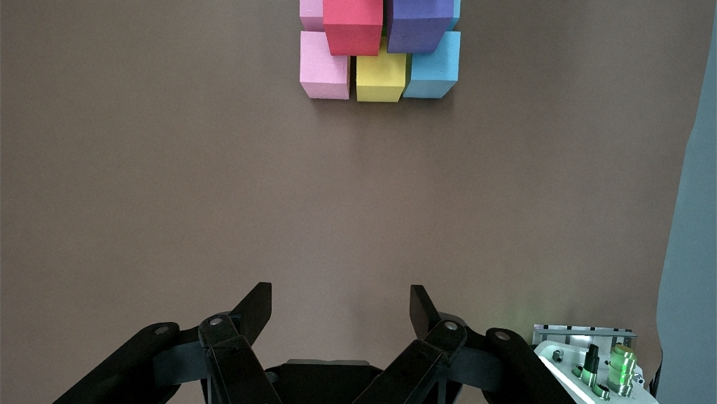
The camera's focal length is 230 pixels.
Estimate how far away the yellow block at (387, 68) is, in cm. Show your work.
Physical span ≈ 6.2 cm
Opposite edges: (356, 68), (405, 69)
Span in the image = √((405 − 356)² + (69 − 68)²) = 49 px
Depth = focal length × physical span / span in the image = 230 × 6.2 / 49 = 29.1 cm
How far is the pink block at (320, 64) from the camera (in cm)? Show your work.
Physical span ≈ 6.6 cm
Opposite edges: (300, 64), (350, 65)
Span in the image = √((350 − 300)² + (65 − 64)²) = 50 px
Depth = focal length × physical span / span in the image = 230 × 6.6 / 50 = 30.4 cm
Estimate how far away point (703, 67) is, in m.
0.344
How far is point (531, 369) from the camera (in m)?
0.076
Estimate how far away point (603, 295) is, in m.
0.385
